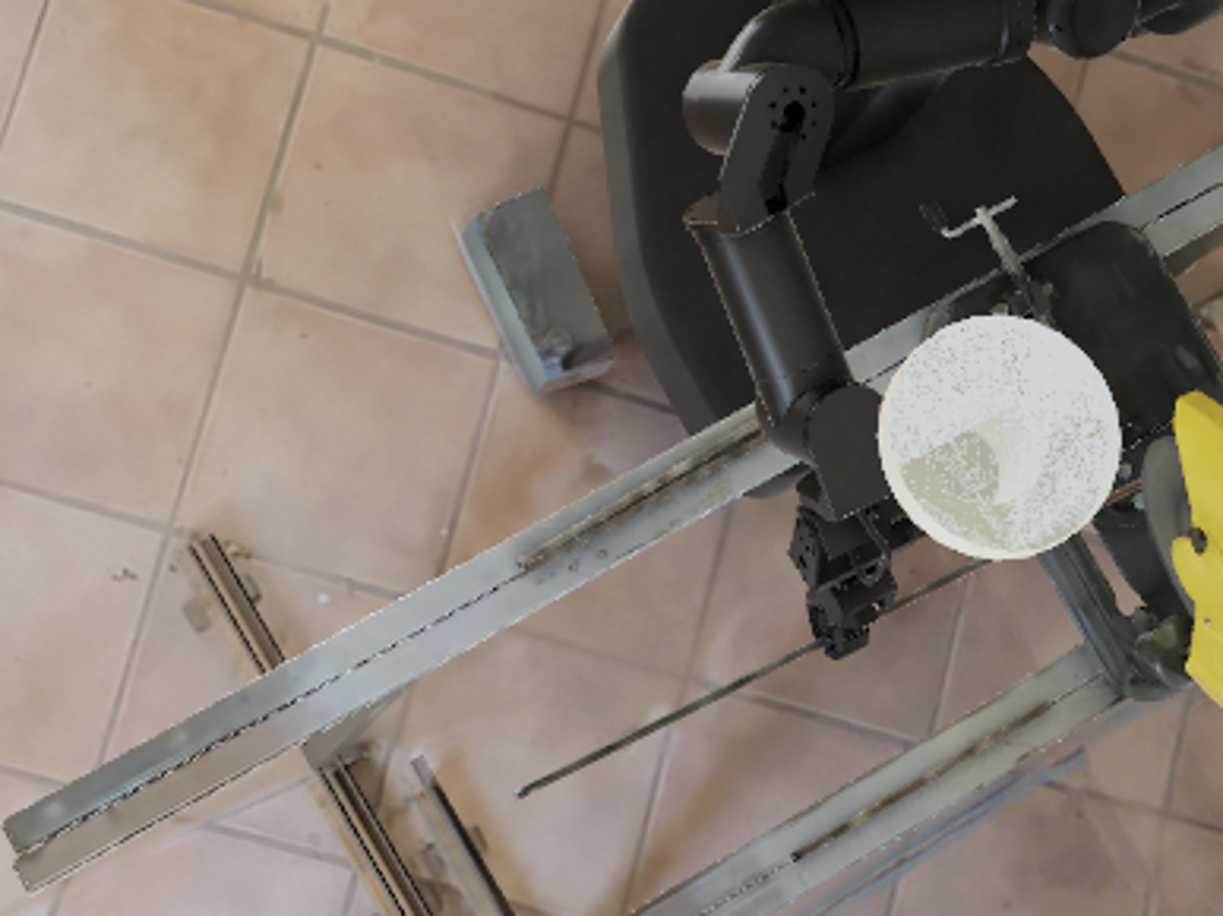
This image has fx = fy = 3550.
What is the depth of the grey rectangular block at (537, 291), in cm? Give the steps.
Physical span ~ 22.5 cm
Edge pixels: (499, 203), (577, 381)
Span in pixels = sqrt((577 - 499)**2 + (381 - 203)**2) = 194 px
Distance from the camera = focal length * physical span / span in pixels = 3550 * 22.5 / 194 = 411.7 cm
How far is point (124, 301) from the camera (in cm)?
405.2
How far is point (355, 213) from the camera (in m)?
4.158
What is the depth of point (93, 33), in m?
4.121
